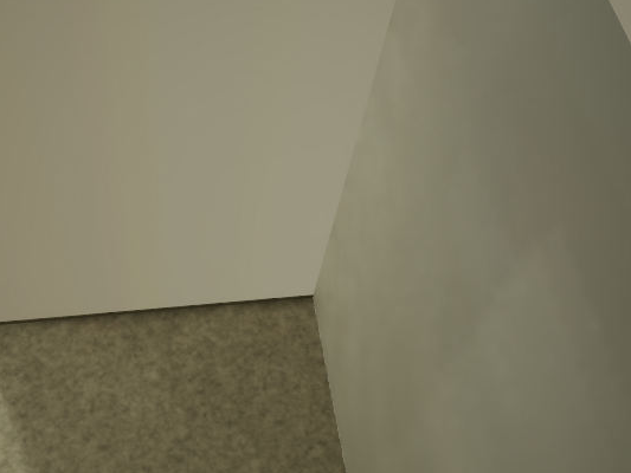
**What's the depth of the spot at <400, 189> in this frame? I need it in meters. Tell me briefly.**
Roughly 2.36 metres.

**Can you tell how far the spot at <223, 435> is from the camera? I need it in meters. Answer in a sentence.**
The camera is 3.33 metres from the spot at <223, 435>.

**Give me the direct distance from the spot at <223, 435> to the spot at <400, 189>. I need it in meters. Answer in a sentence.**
They're about 1.49 metres apart.

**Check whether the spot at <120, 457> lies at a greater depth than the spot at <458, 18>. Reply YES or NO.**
YES

